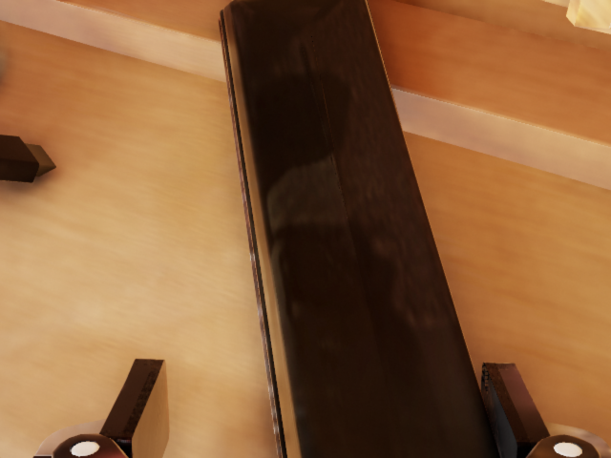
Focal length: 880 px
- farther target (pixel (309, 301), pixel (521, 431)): Pixel (309, 301).
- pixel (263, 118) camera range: 24.7 centimeters.
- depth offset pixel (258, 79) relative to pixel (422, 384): 6.1 centimeters.
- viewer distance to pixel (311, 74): 25.3 centimeters.
